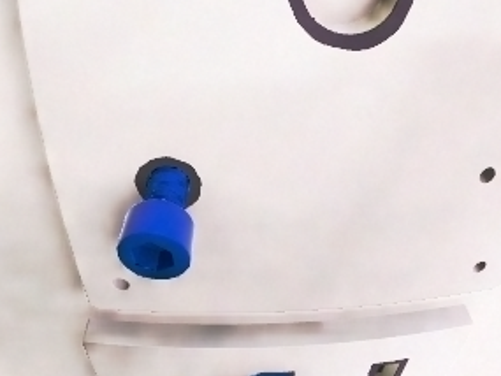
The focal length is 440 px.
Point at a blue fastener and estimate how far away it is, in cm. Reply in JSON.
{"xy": [166, 243], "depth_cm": 6.6}
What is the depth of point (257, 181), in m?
0.083
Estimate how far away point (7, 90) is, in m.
0.084
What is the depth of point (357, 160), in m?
0.081
